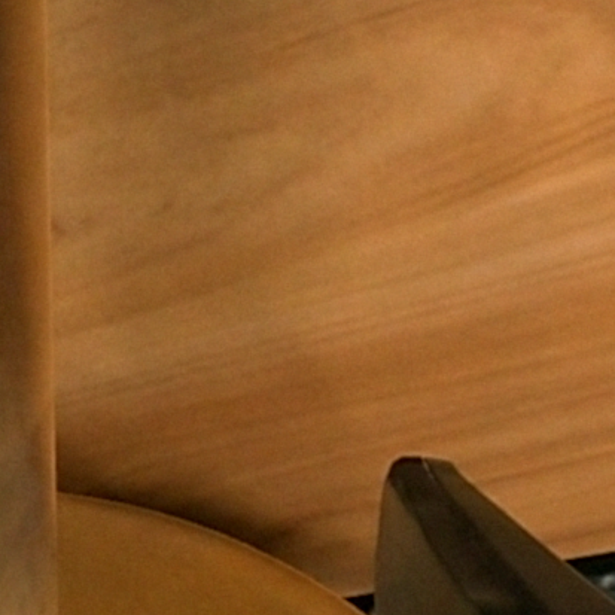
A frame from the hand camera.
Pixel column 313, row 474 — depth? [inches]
Approximately 9.6 inches.
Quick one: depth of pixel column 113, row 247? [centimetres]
The depth is 21.8 centimetres.
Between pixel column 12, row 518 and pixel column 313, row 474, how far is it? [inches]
It's about 4.6 inches.
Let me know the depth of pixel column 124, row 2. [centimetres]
About 18.9 centimetres from the camera.
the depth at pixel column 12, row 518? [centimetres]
13.1 centimetres, roughly.
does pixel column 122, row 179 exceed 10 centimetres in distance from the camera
yes
